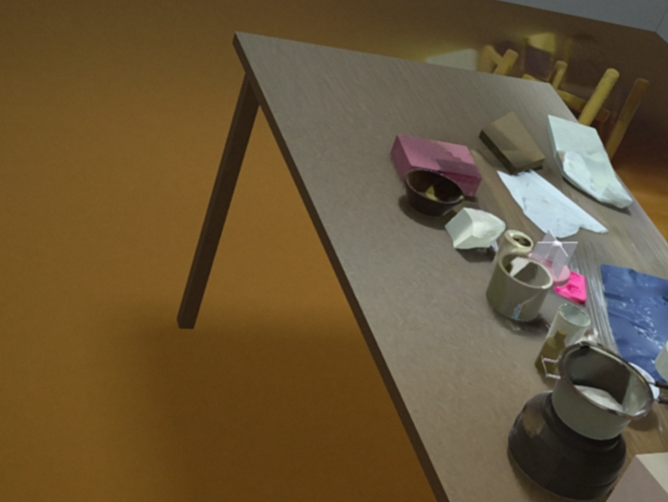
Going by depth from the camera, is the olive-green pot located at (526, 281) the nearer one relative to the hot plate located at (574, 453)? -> no
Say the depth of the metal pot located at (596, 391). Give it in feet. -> 4.8 feet
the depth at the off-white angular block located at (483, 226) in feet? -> 6.1 feet
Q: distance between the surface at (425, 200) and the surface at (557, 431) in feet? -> 2.0 feet
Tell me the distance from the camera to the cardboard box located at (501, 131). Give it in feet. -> 7.6 feet
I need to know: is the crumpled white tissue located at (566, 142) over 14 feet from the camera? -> no
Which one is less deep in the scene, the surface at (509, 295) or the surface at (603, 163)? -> the surface at (509, 295)
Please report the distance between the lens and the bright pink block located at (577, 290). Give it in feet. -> 6.2 feet
